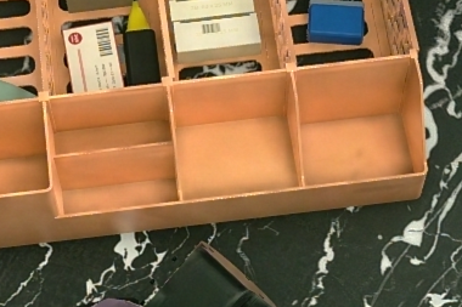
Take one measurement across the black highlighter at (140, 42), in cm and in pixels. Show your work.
Actual span ≈ 2.4 cm
Opposite edges: (123, 45), (156, 41)
Span in the image = √((156 - 123)² + (45 - 41)²) = 33 px
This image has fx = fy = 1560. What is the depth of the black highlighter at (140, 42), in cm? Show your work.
Depth = focal length × actual span / span in the image = 1560 × 2.4 / 33 = 113.5 cm
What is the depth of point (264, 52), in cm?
111.6
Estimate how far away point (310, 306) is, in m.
1.03
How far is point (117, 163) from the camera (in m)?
1.04
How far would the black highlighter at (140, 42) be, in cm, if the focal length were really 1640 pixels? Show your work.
Depth = focal length × actual span / span in the image = 1640 × 2.4 / 33 = 119.3 cm
